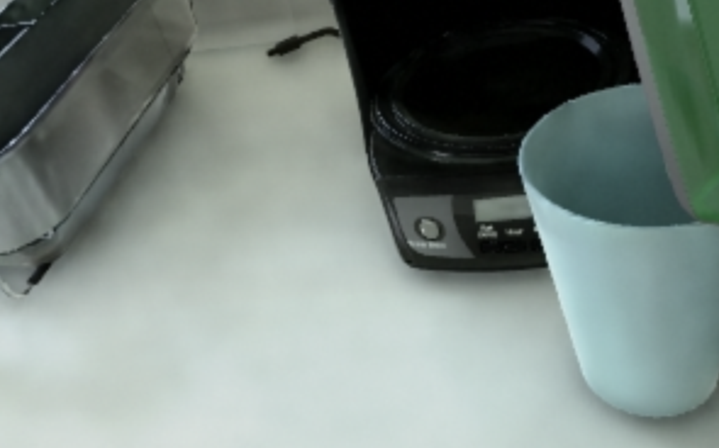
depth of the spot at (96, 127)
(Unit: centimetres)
52.7 centimetres from the camera.

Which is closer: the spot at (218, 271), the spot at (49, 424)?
The closer one is the spot at (49, 424).

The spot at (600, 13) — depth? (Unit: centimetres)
It's 52.8 centimetres away.

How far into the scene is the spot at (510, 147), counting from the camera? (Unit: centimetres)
I'd say 44.9 centimetres.

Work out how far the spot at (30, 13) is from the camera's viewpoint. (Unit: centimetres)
About 53.7 centimetres from the camera.

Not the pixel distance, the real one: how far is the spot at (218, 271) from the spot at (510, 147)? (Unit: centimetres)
Roughly 19.7 centimetres in a straight line.

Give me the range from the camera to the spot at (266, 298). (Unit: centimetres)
I'd estimate 47.5 centimetres.

